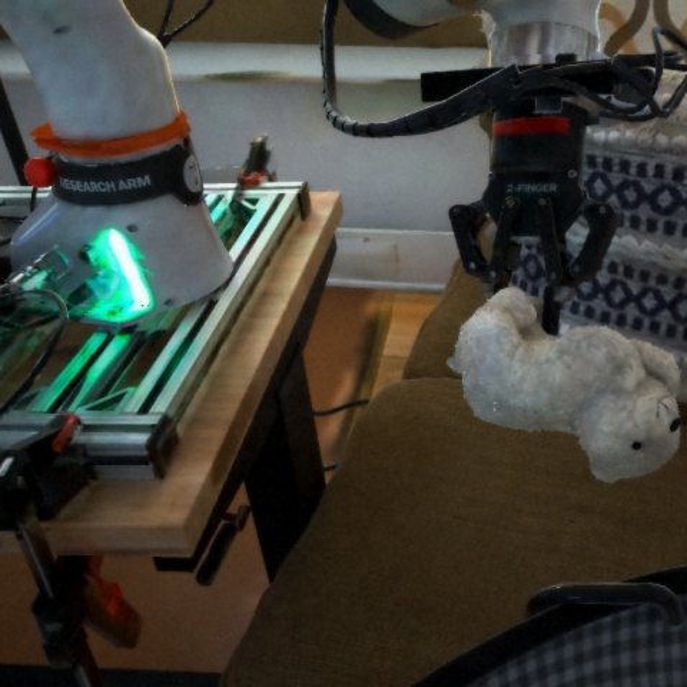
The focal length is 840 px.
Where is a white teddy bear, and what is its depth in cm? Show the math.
Pixel: (621, 425)
Edge pixels: (456, 342), (679, 435)
Size in the image = √((679 - 456)² + (435 - 342)²) = 242 px
Real size ≈ 16.7 cm
Distance = focal length · real size / size in the image = 840 · 16.7 / 242 = 58.0 cm
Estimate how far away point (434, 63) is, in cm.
207.9
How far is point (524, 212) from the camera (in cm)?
65.6
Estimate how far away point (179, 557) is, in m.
0.649
